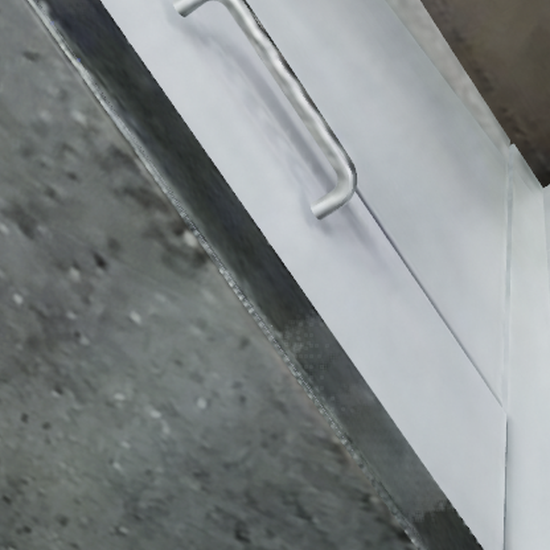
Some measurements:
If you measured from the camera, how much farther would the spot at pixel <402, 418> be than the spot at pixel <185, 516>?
Roughly 7.5 cm
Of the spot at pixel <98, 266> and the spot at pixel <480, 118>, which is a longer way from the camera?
The spot at pixel <480, 118>
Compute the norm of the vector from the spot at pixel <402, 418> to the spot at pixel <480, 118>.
Roughly 57.3 cm
